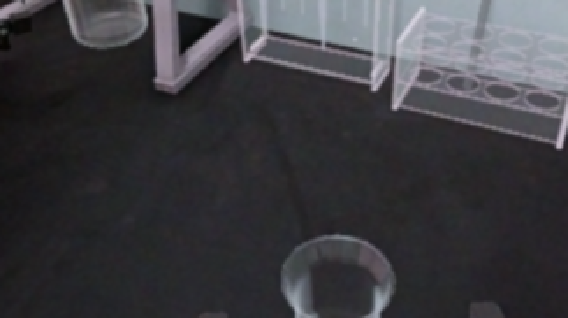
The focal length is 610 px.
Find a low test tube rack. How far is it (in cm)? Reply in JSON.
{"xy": [489, 92], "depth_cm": 59.9}
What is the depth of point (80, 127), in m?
0.58
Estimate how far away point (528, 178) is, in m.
0.51
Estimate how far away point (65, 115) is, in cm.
60.2
